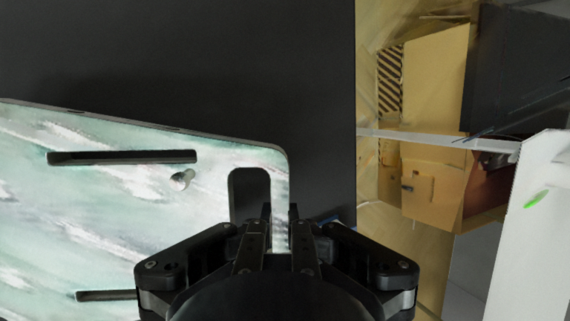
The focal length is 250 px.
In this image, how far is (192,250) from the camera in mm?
130

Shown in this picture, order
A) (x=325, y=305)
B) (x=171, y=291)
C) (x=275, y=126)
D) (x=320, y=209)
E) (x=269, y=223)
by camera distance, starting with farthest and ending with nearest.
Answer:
(x=320, y=209), (x=275, y=126), (x=269, y=223), (x=171, y=291), (x=325, y=305)

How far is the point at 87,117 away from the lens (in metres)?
0.168

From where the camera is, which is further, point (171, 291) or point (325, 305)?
point (171, 291)

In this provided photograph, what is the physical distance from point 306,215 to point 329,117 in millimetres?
135

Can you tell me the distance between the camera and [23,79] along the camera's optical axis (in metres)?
0.206

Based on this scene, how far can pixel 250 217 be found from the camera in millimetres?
310

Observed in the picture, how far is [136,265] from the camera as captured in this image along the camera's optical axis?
115mm

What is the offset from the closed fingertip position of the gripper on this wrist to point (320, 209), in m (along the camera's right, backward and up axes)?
(0.054, -0.145, -0.024)

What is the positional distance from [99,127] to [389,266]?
0.193m

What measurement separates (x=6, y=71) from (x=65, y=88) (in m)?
0.038

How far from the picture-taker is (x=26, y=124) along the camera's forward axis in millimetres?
167

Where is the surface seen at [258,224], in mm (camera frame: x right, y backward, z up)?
(-16, -158, -39)

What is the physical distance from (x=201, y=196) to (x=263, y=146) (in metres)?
0.057

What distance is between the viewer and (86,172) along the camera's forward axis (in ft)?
0.576

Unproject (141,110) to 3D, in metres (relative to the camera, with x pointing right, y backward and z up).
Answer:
(-0.138, -0.243, 0.048)

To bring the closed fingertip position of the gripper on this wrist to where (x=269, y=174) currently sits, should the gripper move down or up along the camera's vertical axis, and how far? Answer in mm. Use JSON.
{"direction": "up", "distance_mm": 34}

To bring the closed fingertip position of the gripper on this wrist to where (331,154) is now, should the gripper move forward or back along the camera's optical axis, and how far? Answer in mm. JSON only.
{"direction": "forward", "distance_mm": 135}

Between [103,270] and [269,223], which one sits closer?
[269,223]

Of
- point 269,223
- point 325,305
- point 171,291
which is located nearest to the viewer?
point 325,305

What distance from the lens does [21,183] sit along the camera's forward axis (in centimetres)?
17.5

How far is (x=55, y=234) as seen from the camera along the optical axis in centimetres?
18.4

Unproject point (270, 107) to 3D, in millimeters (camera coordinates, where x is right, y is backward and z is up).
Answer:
(-17, -295, 62)

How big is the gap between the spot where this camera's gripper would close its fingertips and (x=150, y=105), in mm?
164

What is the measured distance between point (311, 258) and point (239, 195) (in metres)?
0.197

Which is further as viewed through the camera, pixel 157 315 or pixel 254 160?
pixel 254 160

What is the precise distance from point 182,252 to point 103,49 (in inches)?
8.06
